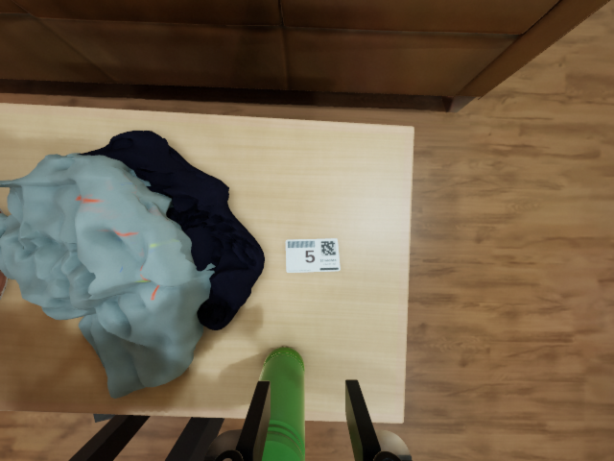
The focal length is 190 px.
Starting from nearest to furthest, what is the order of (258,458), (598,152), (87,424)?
(258,458) → (87,424) → (598,152)

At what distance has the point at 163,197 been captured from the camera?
255 millimetres

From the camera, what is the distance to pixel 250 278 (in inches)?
11.69

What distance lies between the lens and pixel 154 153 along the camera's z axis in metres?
0.277

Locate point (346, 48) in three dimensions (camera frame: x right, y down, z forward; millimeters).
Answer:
(107, -487, 521)

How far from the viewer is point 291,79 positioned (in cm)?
63.0

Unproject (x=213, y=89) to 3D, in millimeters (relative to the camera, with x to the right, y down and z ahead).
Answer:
(-371, -558, 772)

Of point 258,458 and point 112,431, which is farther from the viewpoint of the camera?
point 112,431

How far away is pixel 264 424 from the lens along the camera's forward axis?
96 millimetres

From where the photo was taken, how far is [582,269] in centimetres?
78.4

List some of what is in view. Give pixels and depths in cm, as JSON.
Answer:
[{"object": "light blue shirt", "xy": [66, 264], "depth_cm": 21.5}, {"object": "brown sofa", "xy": [461, 64], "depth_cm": 56.0}, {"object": "card", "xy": [316, 261], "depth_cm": 31.8}, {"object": "dark navy cloth", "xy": [212, 196], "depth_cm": 29.3}]

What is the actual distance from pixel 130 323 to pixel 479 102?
4.065ft

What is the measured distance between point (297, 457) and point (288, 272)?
197 mm

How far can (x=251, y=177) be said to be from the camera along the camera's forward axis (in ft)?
1.052

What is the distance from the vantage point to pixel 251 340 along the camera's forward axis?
316 millimetres

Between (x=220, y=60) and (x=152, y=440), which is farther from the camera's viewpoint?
(x=152, y=440)

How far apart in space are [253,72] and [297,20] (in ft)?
0.717

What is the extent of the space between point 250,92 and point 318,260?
790 millimetres
